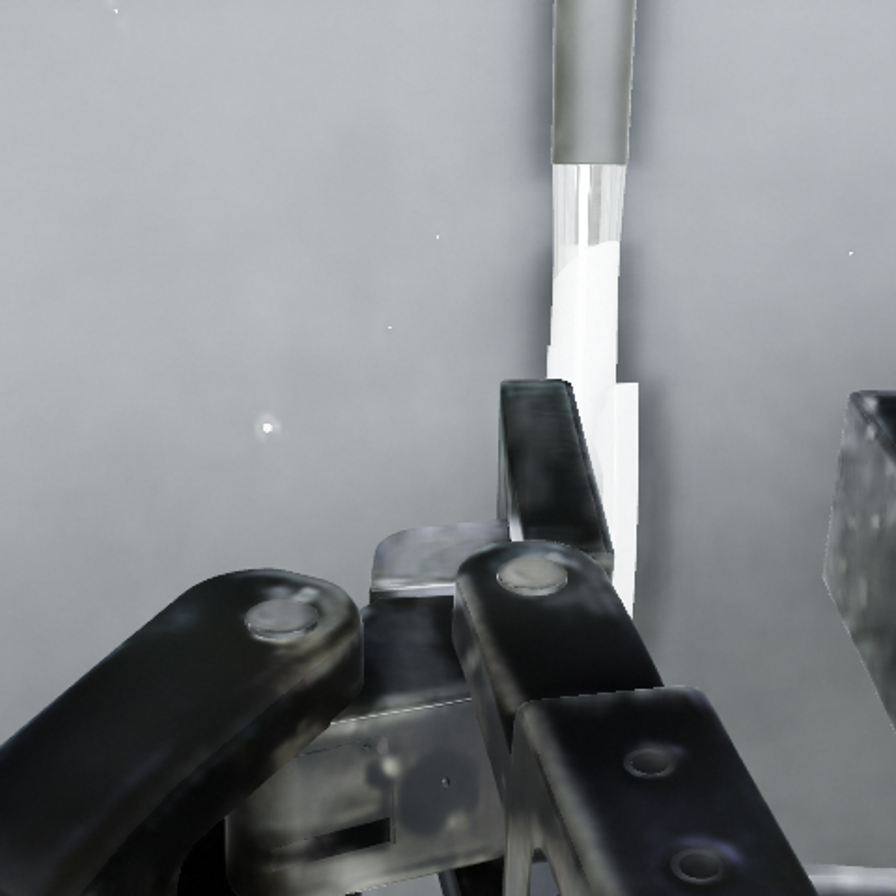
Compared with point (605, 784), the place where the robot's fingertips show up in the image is higher.
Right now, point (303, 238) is 0.088 m from the gripper tips.
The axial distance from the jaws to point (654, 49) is 0.085 m.
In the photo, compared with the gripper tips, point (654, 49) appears higher.
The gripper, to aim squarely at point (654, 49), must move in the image up.
